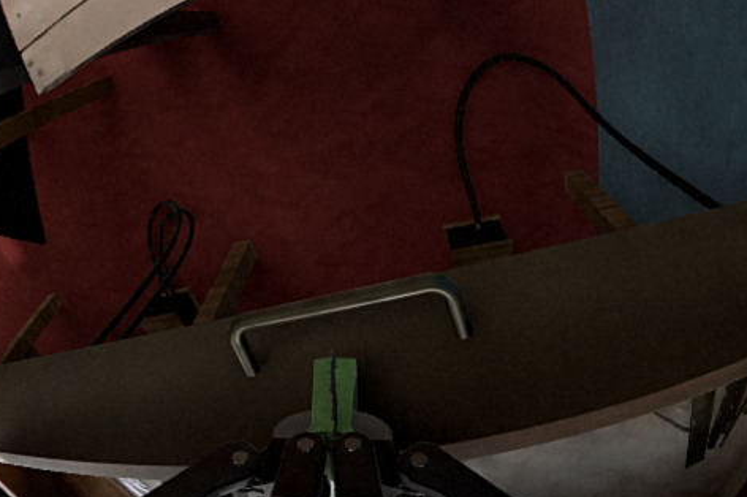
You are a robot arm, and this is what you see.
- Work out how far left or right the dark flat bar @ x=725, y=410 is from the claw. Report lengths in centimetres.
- Right: 33.2 cm
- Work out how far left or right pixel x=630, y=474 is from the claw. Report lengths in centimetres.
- Right: 26.6 cm
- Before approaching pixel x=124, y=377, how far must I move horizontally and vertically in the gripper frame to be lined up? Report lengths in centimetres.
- Left: 13.3 cm / down: 5.1 cm
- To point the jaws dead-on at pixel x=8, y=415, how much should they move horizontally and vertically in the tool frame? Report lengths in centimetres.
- Left: 24.8 cm / down: 8.7 cm
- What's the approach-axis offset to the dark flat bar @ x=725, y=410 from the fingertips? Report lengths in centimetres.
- 4.9 cm
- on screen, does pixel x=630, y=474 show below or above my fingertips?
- Below
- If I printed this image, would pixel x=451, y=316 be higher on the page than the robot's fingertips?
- Yes
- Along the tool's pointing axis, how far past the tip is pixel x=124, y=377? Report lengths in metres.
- 0.048 m
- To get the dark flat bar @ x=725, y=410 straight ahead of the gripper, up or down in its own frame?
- Down
